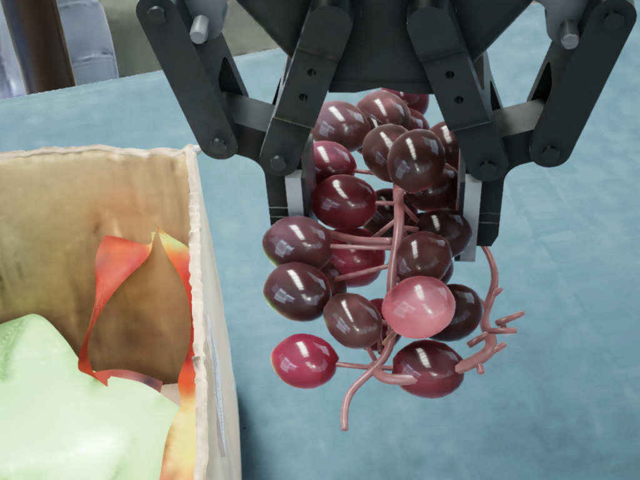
Input: what depth is the dark red grapes located at (325, 253) at
Output: 337 millimeters.
Input: How far into the scene is the spot at pixel (28, 454), counting from the camera?
Output: 485 millimeters.
Input: Range to the spot at pixel (218, 239)?
Output: 681 millimeters.
